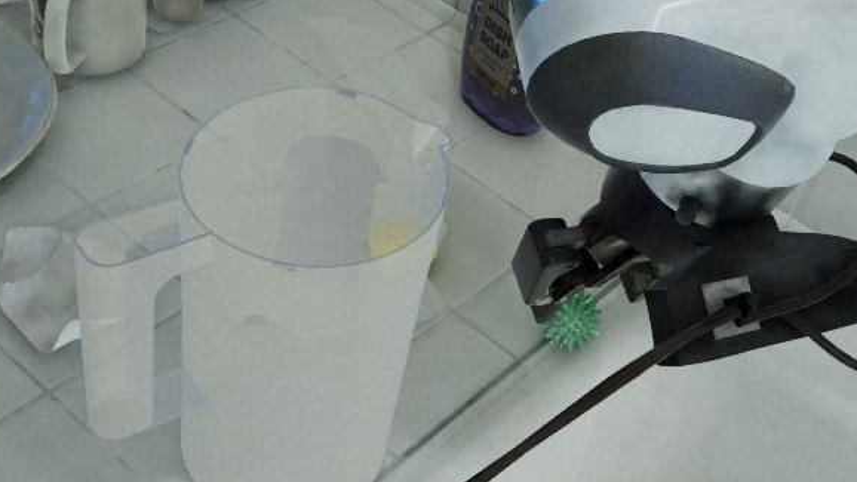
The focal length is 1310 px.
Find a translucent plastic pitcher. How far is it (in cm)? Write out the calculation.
Pixel: (334, 224)
Endpoints: (195, 481), (293, 86)
Apparent span = sqrt((293 - 195)^2 + (481 - 86)^2) = 407 px
True span: about 21.8 cm
Depth = focal length * true span / apparent span = 1310 * 21.8 / 407 = 70.2 cm
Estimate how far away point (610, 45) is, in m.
0.509
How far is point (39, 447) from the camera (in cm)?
71.4
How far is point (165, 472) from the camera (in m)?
0.716
